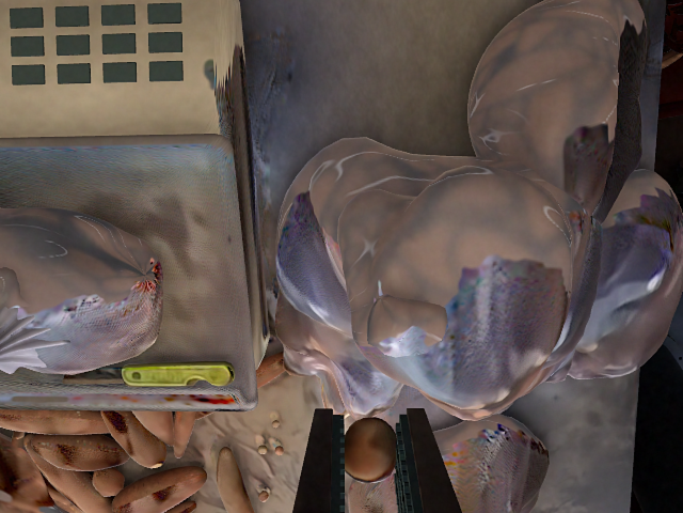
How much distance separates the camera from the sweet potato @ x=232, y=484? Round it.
74 cm.

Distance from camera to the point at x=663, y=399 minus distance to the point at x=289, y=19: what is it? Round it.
50 cm.

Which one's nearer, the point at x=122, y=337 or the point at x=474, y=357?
The point at x=474, y=357.

